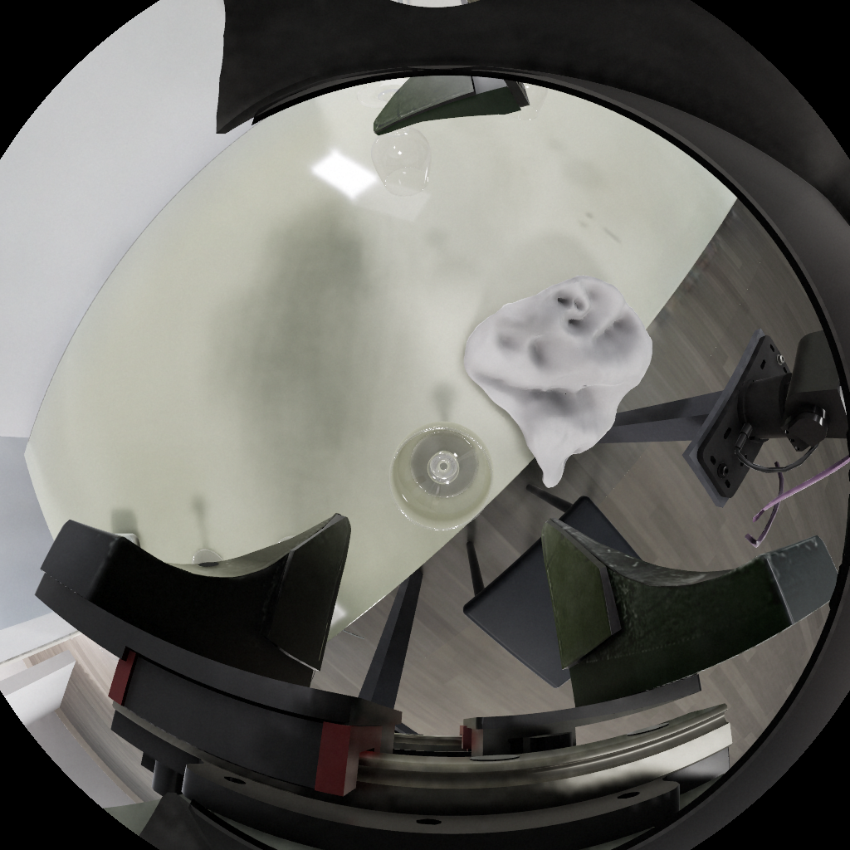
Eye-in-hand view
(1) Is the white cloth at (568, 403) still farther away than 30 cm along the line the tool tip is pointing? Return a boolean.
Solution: False
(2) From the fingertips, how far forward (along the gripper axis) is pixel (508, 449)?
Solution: Around 12.2 cm
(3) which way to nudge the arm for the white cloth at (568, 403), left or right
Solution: Right
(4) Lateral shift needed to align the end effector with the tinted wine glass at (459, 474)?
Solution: Right by 1.2 cm
